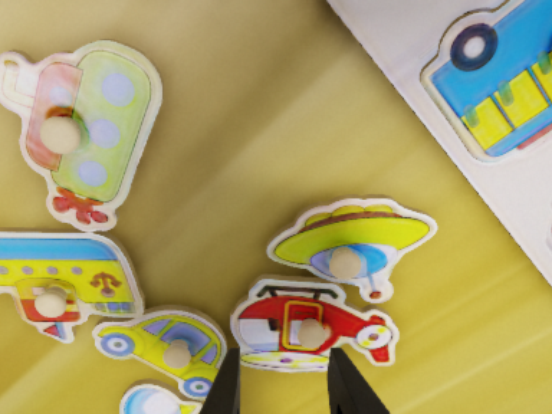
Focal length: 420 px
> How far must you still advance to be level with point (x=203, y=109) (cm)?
Estimated 5.3 cm.
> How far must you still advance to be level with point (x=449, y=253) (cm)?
Estimated 5.2 cm.
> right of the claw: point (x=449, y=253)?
yes
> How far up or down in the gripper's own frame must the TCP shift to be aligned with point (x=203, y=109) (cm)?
It's 6.0 cm up.
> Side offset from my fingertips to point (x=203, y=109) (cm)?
2.6 cm left.
